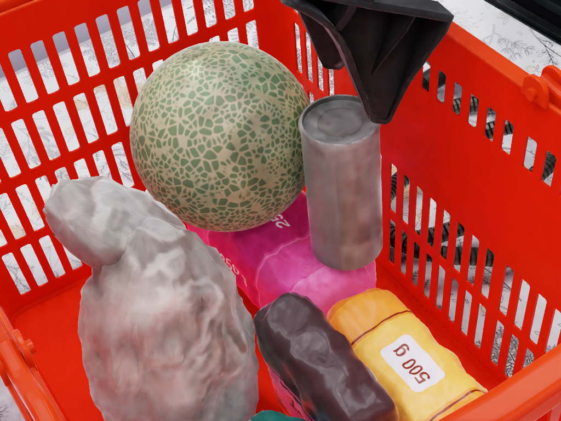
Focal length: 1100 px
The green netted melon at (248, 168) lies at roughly 70.3 cm from the camera.
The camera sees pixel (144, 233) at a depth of 61.7 cm.
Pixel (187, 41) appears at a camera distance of 79.9 cm.
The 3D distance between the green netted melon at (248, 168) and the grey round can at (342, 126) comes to 6.7 cm.
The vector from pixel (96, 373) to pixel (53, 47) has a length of 23.3 cm.
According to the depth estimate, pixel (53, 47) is 74.7 cm from the camera.
